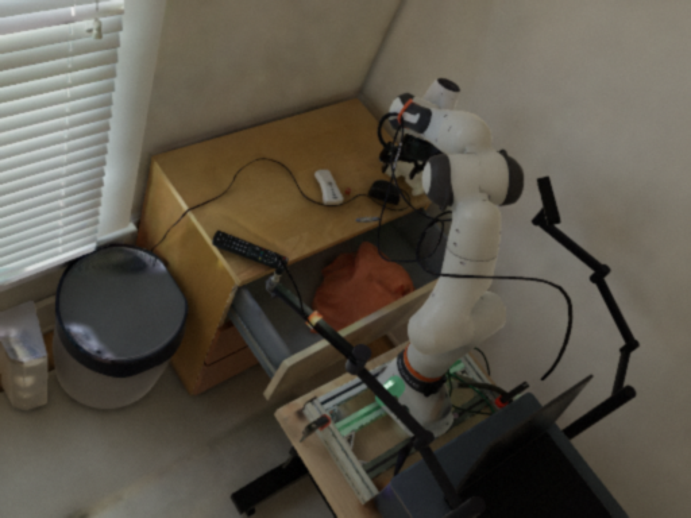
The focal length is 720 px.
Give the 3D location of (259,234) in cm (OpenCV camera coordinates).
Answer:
(-24.3, -7.1, 202.5)

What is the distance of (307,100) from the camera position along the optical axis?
2.419 meters

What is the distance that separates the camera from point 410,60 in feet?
7.775

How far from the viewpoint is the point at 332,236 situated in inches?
83.07

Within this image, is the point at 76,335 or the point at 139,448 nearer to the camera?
the point at 76,335

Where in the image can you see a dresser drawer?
(228,370)

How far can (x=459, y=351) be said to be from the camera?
167.7 cm

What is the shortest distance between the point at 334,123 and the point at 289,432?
109.1 cm

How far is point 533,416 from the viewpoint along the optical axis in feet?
4.860

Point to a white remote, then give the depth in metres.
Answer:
(334, 198), 2.159 metres

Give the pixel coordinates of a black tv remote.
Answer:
(265, 258)

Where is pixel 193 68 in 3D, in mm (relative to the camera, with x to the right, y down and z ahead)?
(-406, -510, 1910)

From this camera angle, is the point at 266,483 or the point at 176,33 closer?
the point at 176,33

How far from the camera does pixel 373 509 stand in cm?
171.8

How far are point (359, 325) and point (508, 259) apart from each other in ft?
2.009

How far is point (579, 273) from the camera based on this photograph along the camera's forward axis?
2.133m

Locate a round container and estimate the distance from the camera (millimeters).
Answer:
(76, 378), 2182 millimeters

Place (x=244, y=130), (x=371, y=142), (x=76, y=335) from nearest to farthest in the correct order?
(x=76, y=335)
(x=244, y=130)
(x=371, y=142)

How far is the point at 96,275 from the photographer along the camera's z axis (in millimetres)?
2167

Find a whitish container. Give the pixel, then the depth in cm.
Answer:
(26, 387), 214.5 cm

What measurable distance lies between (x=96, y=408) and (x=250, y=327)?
0.707m

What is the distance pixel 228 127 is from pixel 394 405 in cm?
118.7
